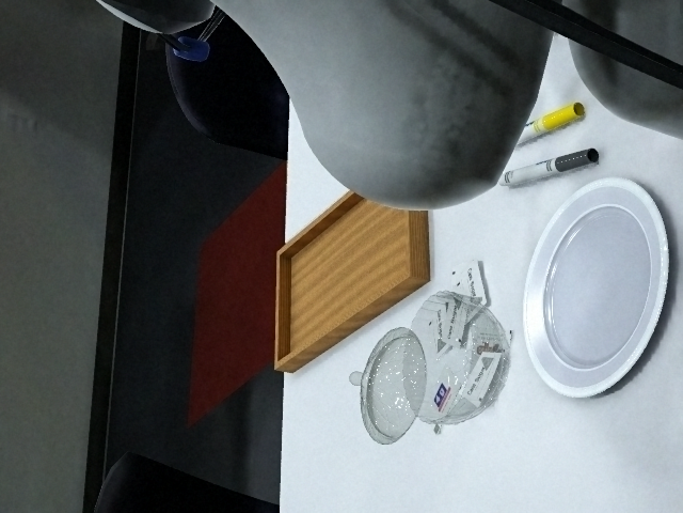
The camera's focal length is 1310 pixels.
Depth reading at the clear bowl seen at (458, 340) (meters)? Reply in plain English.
About 1.3 m from the camera.

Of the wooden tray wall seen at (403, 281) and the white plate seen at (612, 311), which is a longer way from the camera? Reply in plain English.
The more distant is the wooden tray wall.

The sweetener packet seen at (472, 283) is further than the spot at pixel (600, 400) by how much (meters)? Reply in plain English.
It's 0.2 m deeper.

